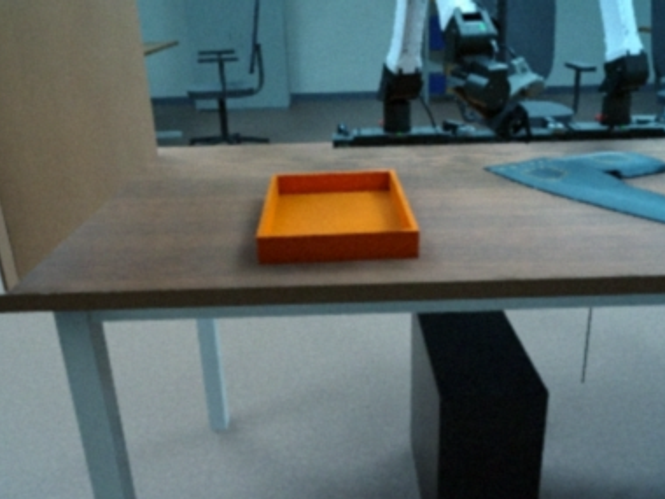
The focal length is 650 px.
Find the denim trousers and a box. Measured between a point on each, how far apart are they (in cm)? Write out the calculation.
Denim trousers: pixel (562, 177), depth ≈ 116.7 cm
Box: pixel (322, 221), depth ≈ 98.5 cm
Difference in the image plane ≈ 43.1 cm
Depth difference = 116.7 − 98.5 = 18.2 cm
Distance = √(difference in the image plane² + depth difference²) = √(43.1² + 18.2²) = 46.8 cm
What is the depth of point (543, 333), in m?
2.153
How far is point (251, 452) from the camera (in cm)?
163.3
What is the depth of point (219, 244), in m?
0.921
